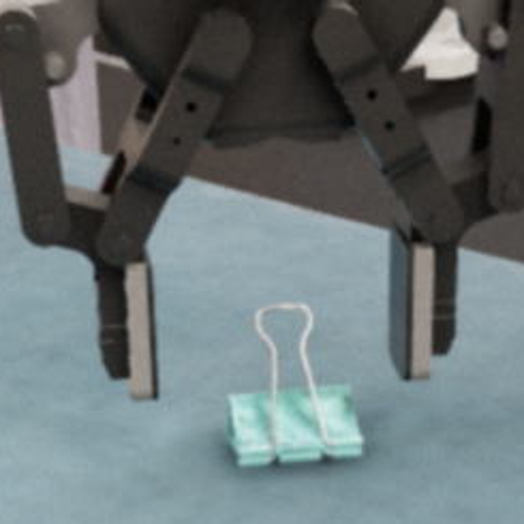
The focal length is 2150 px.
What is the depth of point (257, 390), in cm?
59.8
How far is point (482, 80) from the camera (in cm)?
53.5
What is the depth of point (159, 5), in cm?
50.5
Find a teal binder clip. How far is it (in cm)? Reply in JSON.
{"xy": [255, 418], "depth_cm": 55.4}
